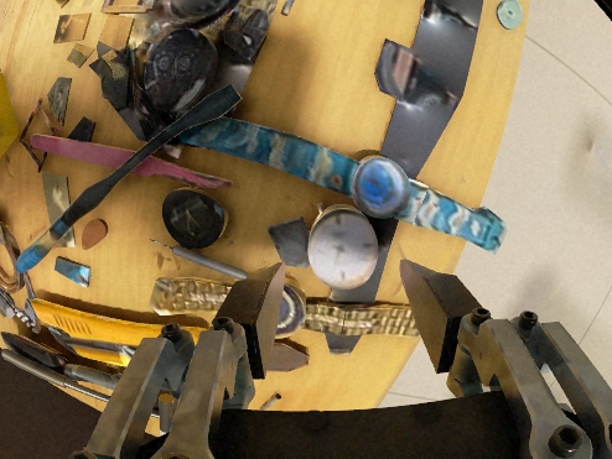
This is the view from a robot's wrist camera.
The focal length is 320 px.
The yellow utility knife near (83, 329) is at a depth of 17.5 centimeters.
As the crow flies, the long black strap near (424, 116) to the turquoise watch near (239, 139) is 8.9 centimeters.
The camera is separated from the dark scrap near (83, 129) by 14.9 centimeters.
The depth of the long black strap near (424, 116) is 14.1 centimeters.
